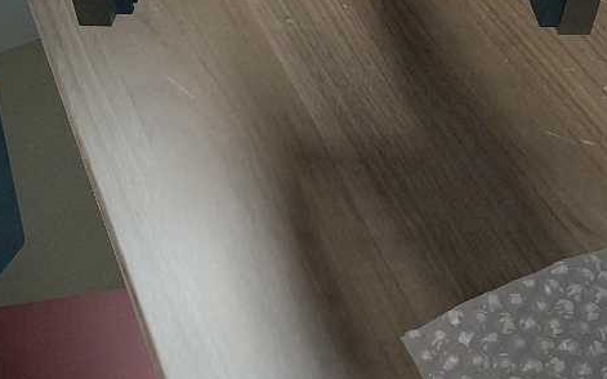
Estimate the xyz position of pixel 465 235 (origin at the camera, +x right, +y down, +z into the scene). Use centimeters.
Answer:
(7.5, 2.1, 31.5)

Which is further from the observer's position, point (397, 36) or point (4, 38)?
point (4, 38)

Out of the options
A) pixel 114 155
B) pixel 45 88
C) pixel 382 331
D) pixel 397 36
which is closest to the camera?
pixel 382 331

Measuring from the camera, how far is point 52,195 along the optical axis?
131.5 centimetres

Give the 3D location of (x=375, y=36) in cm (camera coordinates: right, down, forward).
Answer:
(3.9, -8.3, 37.3)

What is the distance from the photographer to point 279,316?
30.0cm

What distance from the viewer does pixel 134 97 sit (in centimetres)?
35.8

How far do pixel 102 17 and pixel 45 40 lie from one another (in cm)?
27.9

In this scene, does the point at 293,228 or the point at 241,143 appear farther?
the point at 241,143

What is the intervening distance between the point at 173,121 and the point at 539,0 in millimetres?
251

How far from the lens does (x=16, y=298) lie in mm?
1220

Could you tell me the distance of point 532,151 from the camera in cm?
33.5

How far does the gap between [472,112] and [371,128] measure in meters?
0.052

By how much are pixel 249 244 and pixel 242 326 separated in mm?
38

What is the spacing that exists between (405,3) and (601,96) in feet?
0.384

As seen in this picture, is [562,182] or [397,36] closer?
[562,182]

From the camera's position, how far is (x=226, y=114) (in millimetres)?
351

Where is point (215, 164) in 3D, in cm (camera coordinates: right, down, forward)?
(-4.2, -1.2, 33.7)

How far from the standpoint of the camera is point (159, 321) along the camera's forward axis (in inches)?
11.82

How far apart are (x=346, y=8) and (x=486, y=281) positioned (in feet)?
0.567

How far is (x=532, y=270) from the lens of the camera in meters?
0.306

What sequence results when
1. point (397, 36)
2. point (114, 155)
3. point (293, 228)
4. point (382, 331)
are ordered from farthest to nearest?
point (397, 36) → point (114, 155) → point (293, 228) → point (382, 331)

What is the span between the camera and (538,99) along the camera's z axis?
350 millimetres
